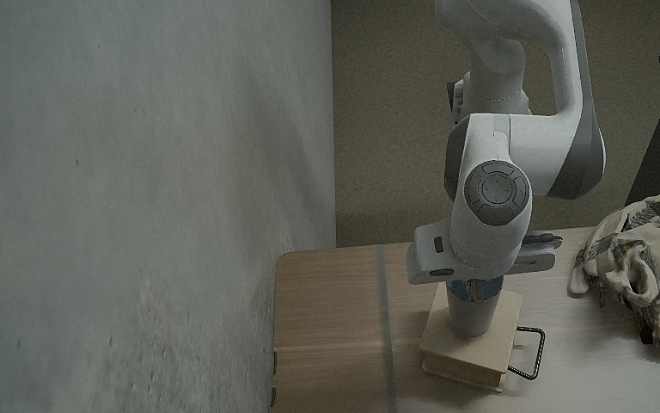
From the viewpoint of this photo, the surface at 612,130 is 250.8 centimeters away.
The direct distance between the surface at 529,350 and the surface at 174,253 works out to 70.3 centimeters.
From the lens, the surface at 189,288 is about 88.3 centimeters away.
Seen from the camera, the surface at 376,264 lies at a depth of 134.7 centimeters.
The vector from the surface at 612,130 to the surface at 3,209 has a length of 243.1 centimeters.
The distance between the lens and the surface at 3,209 is 50.7 centimeters.
The surface at 174,253 lies at roughly 84.6 centimeters from the camera.
The distance from the camera to the surface at 357,337 is 126.3 centimeters.
